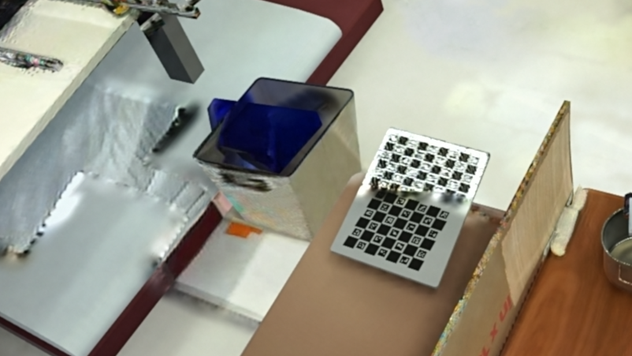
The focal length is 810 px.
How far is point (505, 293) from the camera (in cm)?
102.8
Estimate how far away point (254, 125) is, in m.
2.140
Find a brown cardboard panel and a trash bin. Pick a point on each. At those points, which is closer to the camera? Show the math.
Brown cardboard panel: at (534, 219), depth ~ 105.1 cm
Trash bin: at (273, 181), depth ~ 203.0 cm
Depths: 105.1 < 203.0
Closer: brown cardboard panel
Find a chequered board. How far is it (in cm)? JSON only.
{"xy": [384, 226], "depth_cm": 130.5}
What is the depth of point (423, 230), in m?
1.286
